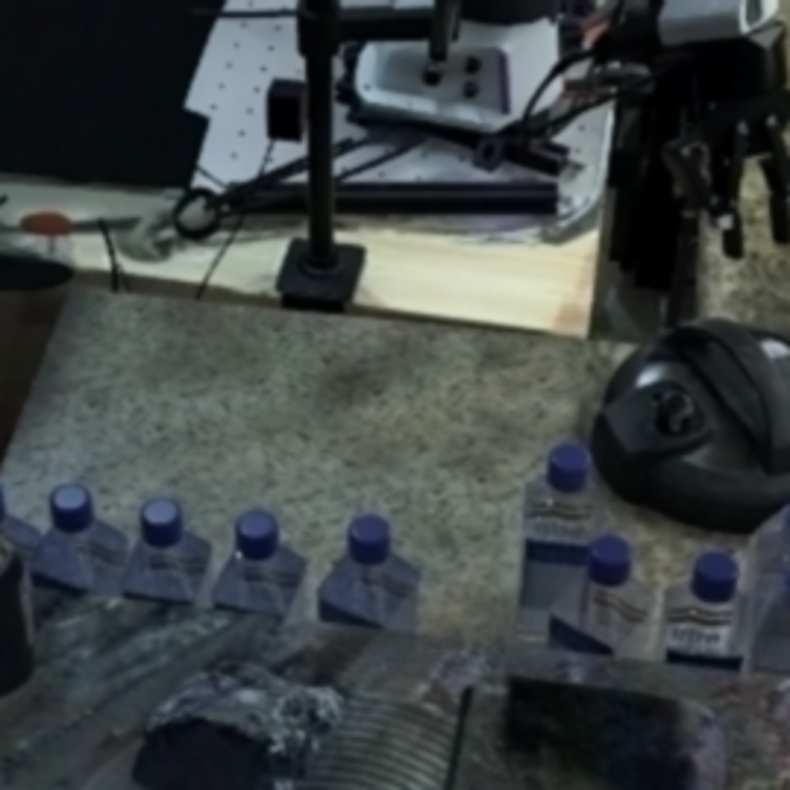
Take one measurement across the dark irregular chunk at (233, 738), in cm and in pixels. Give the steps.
Actual size ≈ 11.2 cm
Edge pixels: (152, 714), (311, 763)
Apparent size = √((311 − 152)² + (763 − 714)²) = 166 px
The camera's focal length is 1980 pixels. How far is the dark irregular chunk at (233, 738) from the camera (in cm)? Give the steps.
Depth = focal length × actual size ÷ apparent size = 1980 × 11.2 ÷ 166 = 133.6 cm
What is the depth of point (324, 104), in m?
1.852
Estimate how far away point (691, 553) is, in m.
1.609
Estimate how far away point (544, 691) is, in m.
1.297
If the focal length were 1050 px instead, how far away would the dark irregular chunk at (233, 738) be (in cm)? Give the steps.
Depth = focal length × actual size ÷ apparent size = 1050 × 11.2 ÷ 166 = 70.8 cm
